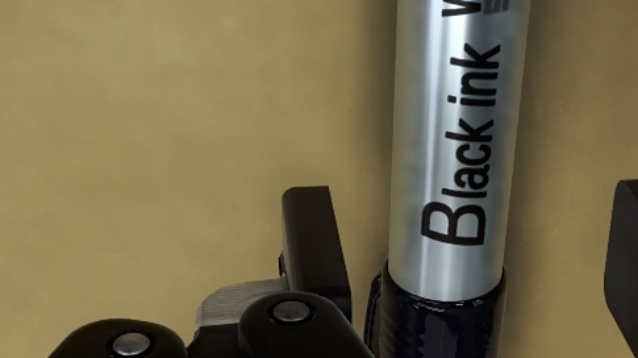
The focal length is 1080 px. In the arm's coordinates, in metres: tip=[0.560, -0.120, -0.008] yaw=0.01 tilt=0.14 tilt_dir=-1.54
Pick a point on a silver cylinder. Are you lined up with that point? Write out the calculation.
Silver cylinder: at (459, 257)
Where the gripper would land: (456, 201)
Offset right in the image: about 0.002 m
Offset up in the image: about -0.011 m
Image right, in the arm's axes = (cos(yaw), sin(yaw)) = (cos(0.01), sin(0.01)) = (1.000, 0.010)
Image up, in the arm's axes = (-sin(yaw), cos(yaw)) = (-0.010, 1.000)
Move = offset right * image right + offset up * image up = 0.002 * (1.000, 0.010) + (-0.011) * (-0.010, 1.000) = (0.002, -0.011) m
Target = tip + move = (0.560, -0.120) + (0.002, -0.011) = (0.562, -0.131) m
Length of the move = sqrt(0.002^2 + (-0.011)^2) = 0.011 m
Lined up (within 0.02 m)? 0.011 < 0.02, so yes
